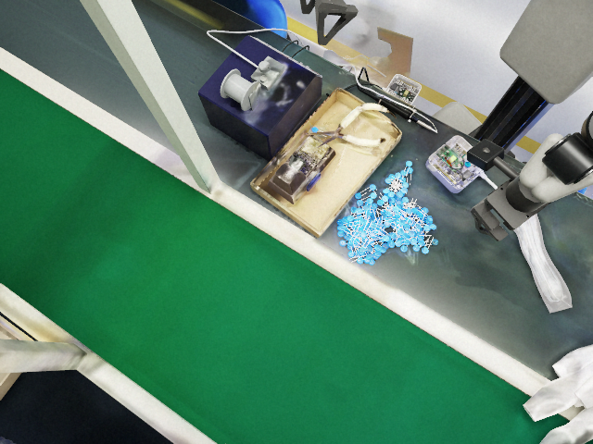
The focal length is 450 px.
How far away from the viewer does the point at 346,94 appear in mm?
999

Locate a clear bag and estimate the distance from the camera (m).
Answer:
(529,235), 0.891 m

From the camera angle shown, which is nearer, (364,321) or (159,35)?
(364,321)

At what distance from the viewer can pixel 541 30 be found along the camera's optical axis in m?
0.82

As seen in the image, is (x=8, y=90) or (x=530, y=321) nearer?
(x=530, y=321)

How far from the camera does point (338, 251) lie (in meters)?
0.93

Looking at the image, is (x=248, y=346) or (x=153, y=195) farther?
(x=153, y=195)

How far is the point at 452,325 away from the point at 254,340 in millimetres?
392

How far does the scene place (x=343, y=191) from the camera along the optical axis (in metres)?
0.96

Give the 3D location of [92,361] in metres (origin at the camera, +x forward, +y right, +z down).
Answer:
(0.873, -0.399, 0.273)

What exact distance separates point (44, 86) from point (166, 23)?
1.070 feet

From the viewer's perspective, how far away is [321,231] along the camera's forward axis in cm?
90.6

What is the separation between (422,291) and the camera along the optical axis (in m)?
0.90

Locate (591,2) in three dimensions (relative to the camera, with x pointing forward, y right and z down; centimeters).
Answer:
(71.1, 47.0, -35.1)

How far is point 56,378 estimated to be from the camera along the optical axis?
0.87 m

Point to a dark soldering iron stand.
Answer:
(286,178)

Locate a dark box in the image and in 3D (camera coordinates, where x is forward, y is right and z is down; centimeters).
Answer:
(243, 108), at (84.9, -10.1, -21.6)

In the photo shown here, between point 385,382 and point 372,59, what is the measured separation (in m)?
1.10

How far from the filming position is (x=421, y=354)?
2.855ft

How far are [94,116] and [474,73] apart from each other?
1535 mm
